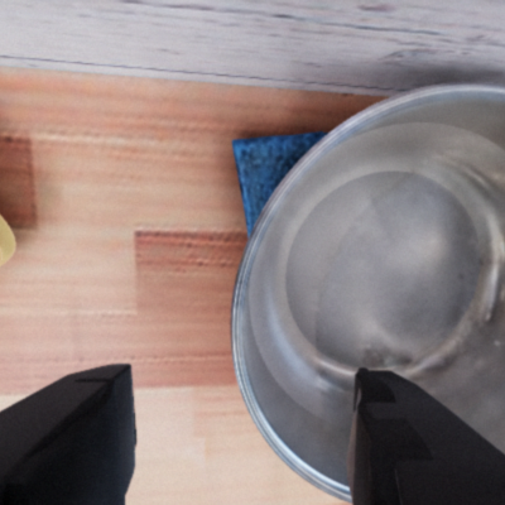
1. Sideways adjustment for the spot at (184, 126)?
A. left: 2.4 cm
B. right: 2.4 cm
A.
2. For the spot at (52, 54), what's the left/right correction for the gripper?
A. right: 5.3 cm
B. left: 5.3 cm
B.
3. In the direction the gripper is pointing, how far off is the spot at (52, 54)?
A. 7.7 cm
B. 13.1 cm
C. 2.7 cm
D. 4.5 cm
D.
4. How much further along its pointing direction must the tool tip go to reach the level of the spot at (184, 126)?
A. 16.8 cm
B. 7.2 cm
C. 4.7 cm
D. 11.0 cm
B.
